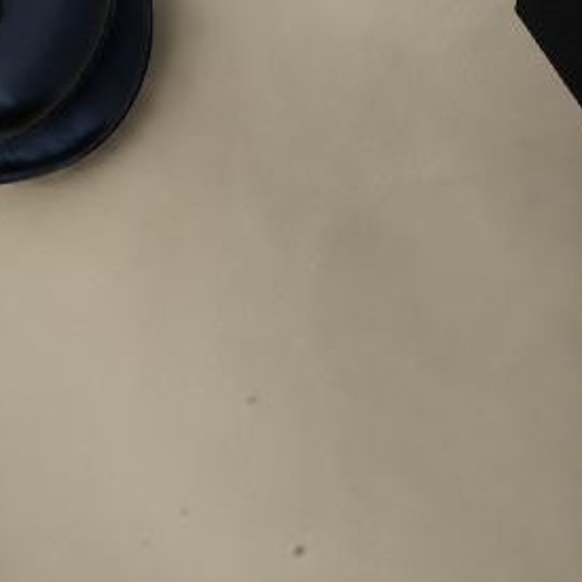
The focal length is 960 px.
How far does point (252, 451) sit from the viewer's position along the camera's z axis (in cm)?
22.8

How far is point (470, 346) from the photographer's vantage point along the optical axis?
0.21m

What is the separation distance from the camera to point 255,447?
22.7 cm

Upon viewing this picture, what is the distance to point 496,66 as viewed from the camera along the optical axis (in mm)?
209

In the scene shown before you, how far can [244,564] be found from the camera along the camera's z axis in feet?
0.75

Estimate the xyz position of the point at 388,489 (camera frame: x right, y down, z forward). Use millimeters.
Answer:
(21, 44, 220)

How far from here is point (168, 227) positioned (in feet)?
0.76

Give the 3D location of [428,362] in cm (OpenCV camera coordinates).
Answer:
(3.0, 1.6, 21.6)

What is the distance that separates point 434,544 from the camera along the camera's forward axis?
0.22 meters

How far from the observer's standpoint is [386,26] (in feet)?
0.70

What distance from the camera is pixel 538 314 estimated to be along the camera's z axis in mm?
209

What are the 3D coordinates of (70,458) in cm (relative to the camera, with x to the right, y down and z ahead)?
(-5.5, 4.2, 24.0)
